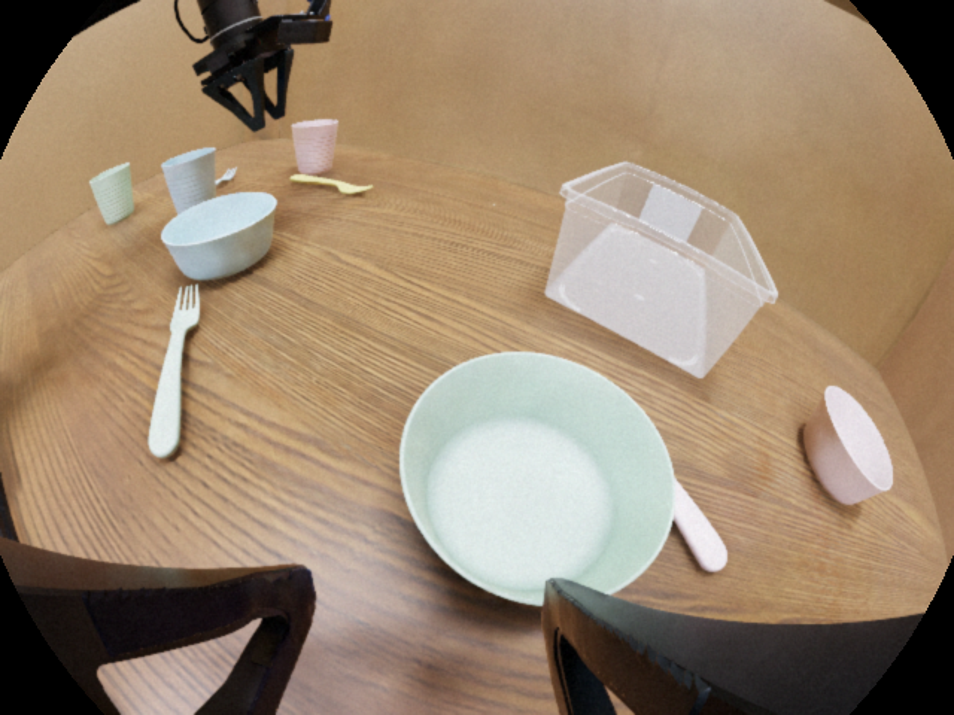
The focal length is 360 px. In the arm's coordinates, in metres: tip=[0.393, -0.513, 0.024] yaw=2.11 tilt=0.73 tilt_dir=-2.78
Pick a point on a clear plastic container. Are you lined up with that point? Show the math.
Clear plastic container: pixel (628, 219)
Where the gripper would land if lowered vertically: (420, 619)
Offset right in the image ~ 0.110 m
Offset up in the image ~ 0.208 m
Image right, in the arm's axes = (cos(yaw), sin(yaw)) = (cos(2.11), sin(2.11)) = (-0.513, 0.858)
Image up, in the arm's axes = (-sin(yaw), cos(yaw)) = (-0.858, -0.513)
Move = offset right * image right + offset up * image up = 0.110 * (-0.513, 0.858) + 0.208 * (-0.858, -0.513) = (-0.235, -0.012) m
New position = tip + move = (0.393, -0.513) + (-0.235, -0.012) = (0.158, -0.525) m
Length of the move = sqrt((-0.235)**2 + (-0.012)**2) = 0.235 m
Lined up (within 0.02 m)? 0.235 >= 0.02, so no
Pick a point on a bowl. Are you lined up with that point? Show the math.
Bowl: pixel (242, 219)
Where the gripper would land if lowered vertically: (420, 619)
Offset right in the image ~ -0.234 m
Offset up in the image ~ 0.310 m
Image right, in the arm's axes = (cos(yaw), sin(yaw)) = (cos(2.11), sin(2.11)) = (-0.513, 0.858)
Image up, in the arm's axes = (-sin(yaw), cos(yaw)) = (-0.858, -0.513)
Move = offset right * image right + offset up * image up = -0.234 * (-0.513, 0.858) + 0.310 * (-0.858, -0.513) = (-0.146, -0.360) m
New position = tip + move = (0.393, -0.513) + (-0.146, -0.360) = (0.247, -0.873) m
Length of the move = sqrt((-0.146)**2 + (-0.360)**2) = 0.388 m
Lined up (within 0.02 m)? 0.388 >= 0.02, so no
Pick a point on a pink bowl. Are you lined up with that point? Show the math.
Pink bowl: pixel (839, 428)
Where the gripper would land if lowered vertically: (420, 619)
Offset right in the image ~ 0.402 m
Offset up in the image ~ 0.102 m
Image right, in the arm's axes = (cos(yaw), sin(yaw)) = (cos(2.11), sin(2.11)) = (-0.513, 0.858)
Image up, in the arm's axes = (-sin(yaw), cos(yaw)) = (-0.858, -0.513)
Move = offset right * image right + offset up * image up = 0.402 * (-0.513, 0.858) + 0.102 * (-0.858, -0.513) = (-0.294, 0.293) m
New position = tip + move = (0.393, -0.513) + (-0.294, 0.293) = (0.099, -0.220) m
Length of the move = sqrt((-0.294)**2 + 0.293**2) = 0.415 m
Lined up (within 0.02 m)? 0.415 >= 0.02, so no
